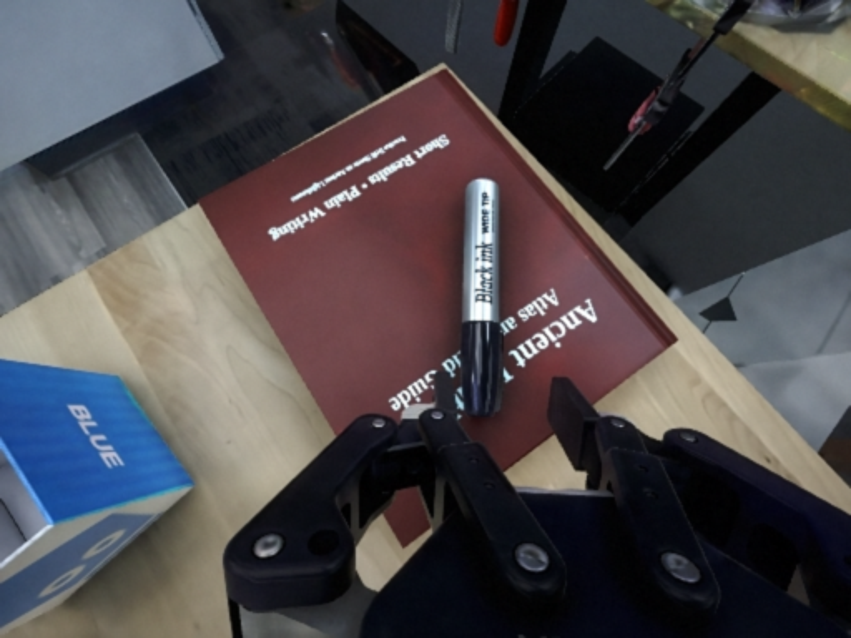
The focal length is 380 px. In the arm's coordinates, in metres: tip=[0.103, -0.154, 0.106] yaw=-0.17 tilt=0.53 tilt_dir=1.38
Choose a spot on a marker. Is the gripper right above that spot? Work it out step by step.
Marker: at (487, 268)
Spot straight below the gripper: (488, 395)
Error right in the image ≈ -0.001 m
Error up in the image ≈ 0.070 m
Image right, in the arm's axes = (cos(yaw), sin(yaw)) = (cos(-0.17), sin(-0.17)) = (0.986, -0.169)
Image up, in the arm's axes = (-sin(yaw), cos(yaw)) = (0.169, 0.986)
Move = error right · image right + error up · image up = -0.001 · (0.986, -0.169) + 0.070 · (0.169, 0.986) = (0.011, 0.069) m
Goal = tip + move = (0.103, -0.154) + (0.011, 0.069) = (0.114, -0.085) m
Distance to move = √(0.011² + 0.069²) = 0.070 m
Lined up (within 0.02 m)? 0.070 ≥ 0.02, so no
